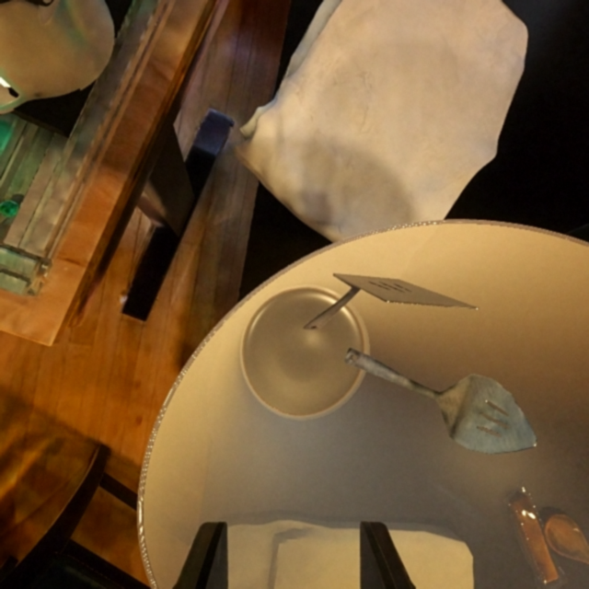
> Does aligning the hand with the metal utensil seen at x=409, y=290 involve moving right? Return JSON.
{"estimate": true}
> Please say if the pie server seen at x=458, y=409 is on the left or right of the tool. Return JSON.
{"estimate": "right"}
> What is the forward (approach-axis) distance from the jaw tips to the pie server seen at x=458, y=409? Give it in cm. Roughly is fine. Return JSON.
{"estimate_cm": 20}
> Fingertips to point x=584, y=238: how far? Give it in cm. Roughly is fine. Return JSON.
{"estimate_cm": 43}
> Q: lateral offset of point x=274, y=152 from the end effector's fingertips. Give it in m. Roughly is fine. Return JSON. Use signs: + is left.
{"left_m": 0.02}
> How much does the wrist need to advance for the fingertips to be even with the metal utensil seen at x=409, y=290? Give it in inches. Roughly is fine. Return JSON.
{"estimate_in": 5}
